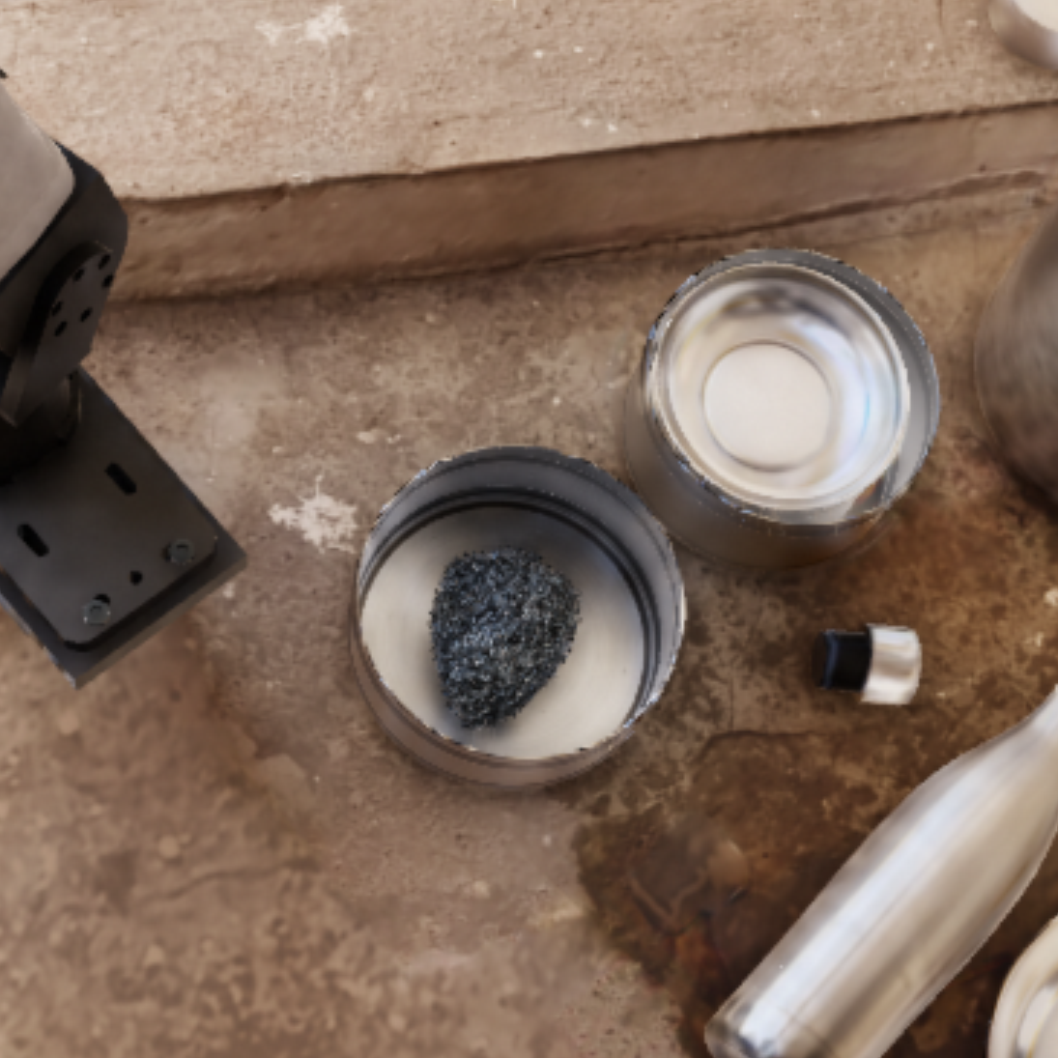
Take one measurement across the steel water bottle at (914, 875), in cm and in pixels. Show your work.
Real span ≈ 6.8 cm
Opposite edges: (869, 835), (986, 938)
Apparent span = √((986 − 869)² + (938 − 835)²) = 156 px
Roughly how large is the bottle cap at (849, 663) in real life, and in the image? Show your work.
Real span ≈ 5.1 cm
Opposite edges: (811, 663), (921, 663)
Apparent span = 921 − 811 = 110 px
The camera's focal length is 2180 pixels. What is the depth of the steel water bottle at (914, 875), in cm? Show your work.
Distance from the camera = focal length × real span ÷ apparent span = 2180 × 6.8 ÷ 156 = 95.0 cm
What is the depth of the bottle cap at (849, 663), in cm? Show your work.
Distance from the camera = focal length × real span ÷ apparent span = 2180 × 5.1 ÷ 110 = 101.1 cm
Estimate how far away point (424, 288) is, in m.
1.065
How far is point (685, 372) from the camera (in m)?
1.004
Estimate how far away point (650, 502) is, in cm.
103.3
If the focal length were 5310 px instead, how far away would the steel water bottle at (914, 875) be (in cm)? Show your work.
Distance from the camera = focal length × real span ÷ apparent span = 5310 × 6.8 ÷ 156 = 231.5 cm
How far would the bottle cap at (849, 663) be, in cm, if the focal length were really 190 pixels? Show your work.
Distance from the camera = focal length × real span ÷ apparent span = 190 × 5.1 ÷ 110 = 8.8 cm
